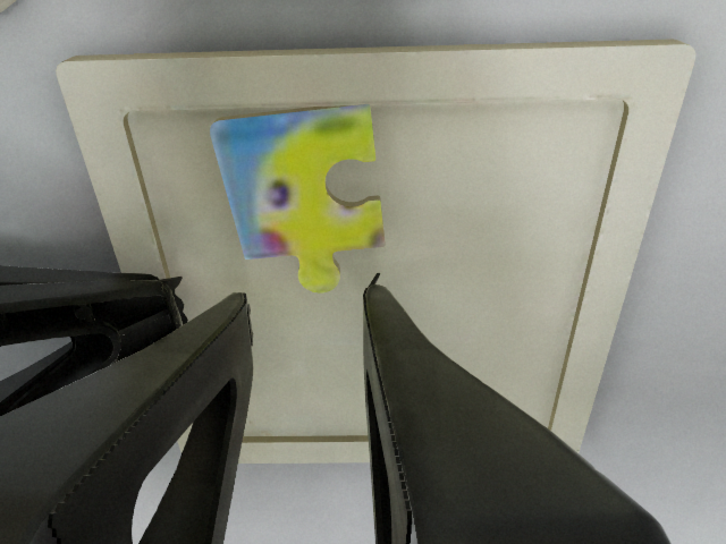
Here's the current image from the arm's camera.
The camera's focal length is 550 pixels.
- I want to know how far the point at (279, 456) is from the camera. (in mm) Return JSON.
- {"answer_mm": 150}
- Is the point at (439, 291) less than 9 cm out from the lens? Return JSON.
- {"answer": false}
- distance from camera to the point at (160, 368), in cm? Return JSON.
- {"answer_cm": 7.0}
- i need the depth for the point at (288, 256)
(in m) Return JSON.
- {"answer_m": 0.116}
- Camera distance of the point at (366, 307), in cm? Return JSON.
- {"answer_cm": 9.6}
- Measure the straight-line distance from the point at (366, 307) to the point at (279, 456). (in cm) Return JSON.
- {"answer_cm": 7.4}
